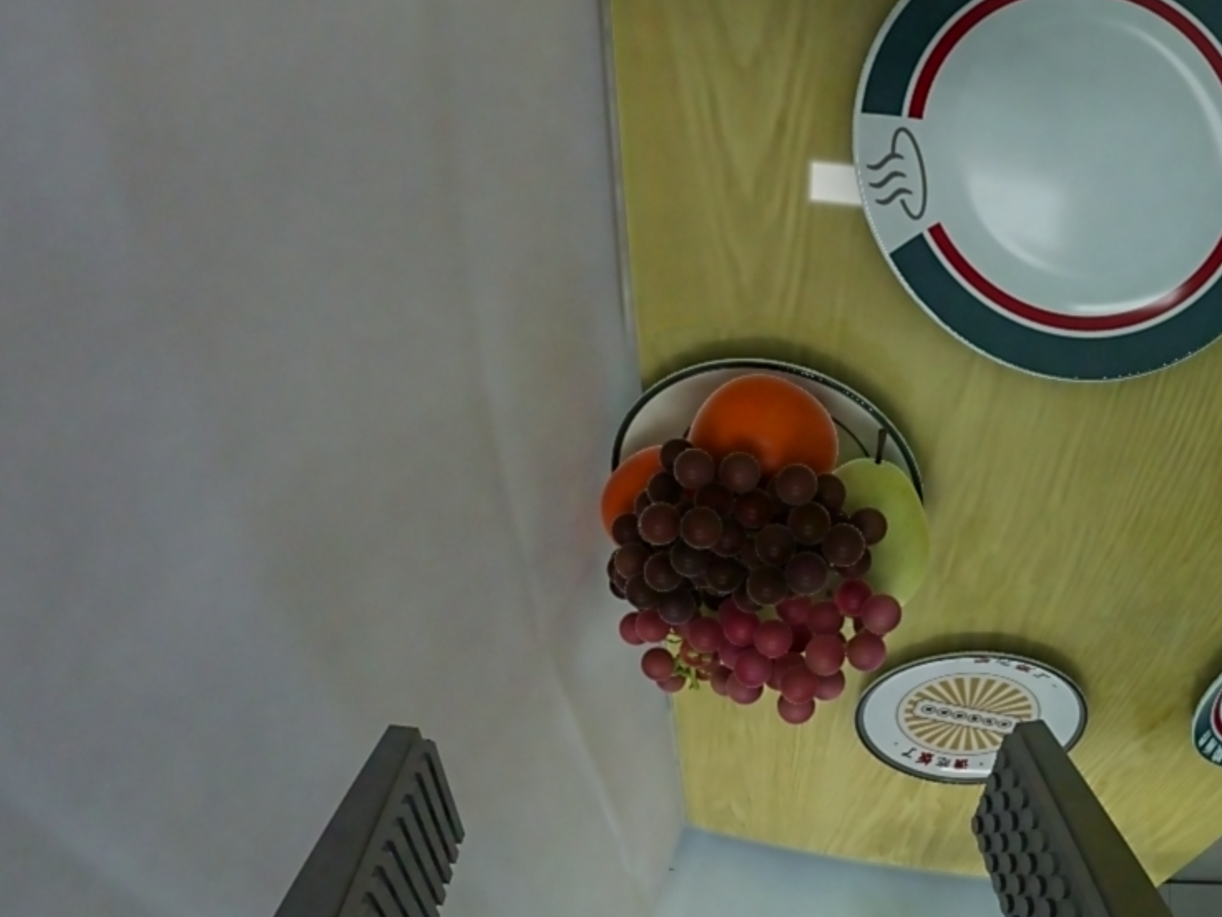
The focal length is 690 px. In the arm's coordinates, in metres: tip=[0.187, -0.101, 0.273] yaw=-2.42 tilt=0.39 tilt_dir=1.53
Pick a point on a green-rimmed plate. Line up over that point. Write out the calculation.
Green-rimmed plate: pixel (1153, 196)
Spot straight below the gripper: (856, 236)
Offset right in the image: about 0.130 m
Offset up in the image: about 0.047 m
Image right, in the arm's axes = (cos(yaw), sin(yaw)) = (cos(-2.42), sin(-2.42)) = (-0.751, -0.661)
Image up, in the arm's axes = (-sin(yaw), cos(yaw)) = (0.661, -0.751)
Move = offset right * image right + offset up * image up = 0.130 * (-0.751, -0.661) + 0.047 * (0.661, -0.751) = (-0.067, -0.121) m
Target = tip + move = (0.187, -0.101) + (-0.067, -0.121) = (0.120, -0.222) m
Distance to move = sqrt((-0.067)^2 + (-0.121)^2) = 0.138 m
Already lined up (within 0.02 m)? 0.138 >= 0.02, so no
